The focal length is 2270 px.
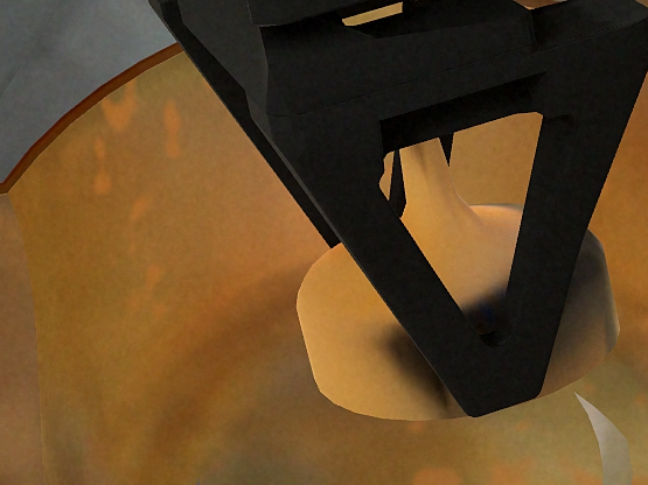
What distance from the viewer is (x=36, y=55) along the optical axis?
0.643 m

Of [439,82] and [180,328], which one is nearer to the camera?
[439,82]

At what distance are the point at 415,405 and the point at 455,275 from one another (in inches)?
1.01

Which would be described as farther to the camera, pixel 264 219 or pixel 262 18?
pixel 264 219

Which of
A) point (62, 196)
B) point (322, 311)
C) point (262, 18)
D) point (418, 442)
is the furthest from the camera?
point (418, 442)

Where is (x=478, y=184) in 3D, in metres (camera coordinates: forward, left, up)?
(0.571, -0.039, 0.015)

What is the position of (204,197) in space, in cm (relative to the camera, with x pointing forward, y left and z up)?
(55.7, 2.9, 1.1)

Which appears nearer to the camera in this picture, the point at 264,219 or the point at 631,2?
the point at 631,2

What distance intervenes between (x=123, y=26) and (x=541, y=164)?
27.2cm

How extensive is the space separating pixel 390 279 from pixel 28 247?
0.145 meters

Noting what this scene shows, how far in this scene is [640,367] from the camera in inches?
22.32

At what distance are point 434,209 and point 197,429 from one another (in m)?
0.147

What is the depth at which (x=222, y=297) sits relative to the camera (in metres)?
0.575

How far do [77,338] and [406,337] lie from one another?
14.3 cm

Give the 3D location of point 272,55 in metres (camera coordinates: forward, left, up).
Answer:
(0.364, 0.008, 0.030)

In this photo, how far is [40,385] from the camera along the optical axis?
0.525m

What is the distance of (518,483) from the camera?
54.8cm

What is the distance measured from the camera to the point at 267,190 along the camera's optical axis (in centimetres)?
56.5

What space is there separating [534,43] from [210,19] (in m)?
0.063

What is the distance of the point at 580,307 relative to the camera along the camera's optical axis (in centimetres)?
42.5

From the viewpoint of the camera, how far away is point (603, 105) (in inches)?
15.11

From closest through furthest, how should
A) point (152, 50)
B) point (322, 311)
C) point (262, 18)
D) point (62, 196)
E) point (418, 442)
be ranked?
point (262, 18)
point (322, 311)
point (62, 196)
point (418, 442)
point (152, 50)

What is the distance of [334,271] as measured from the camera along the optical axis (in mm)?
443
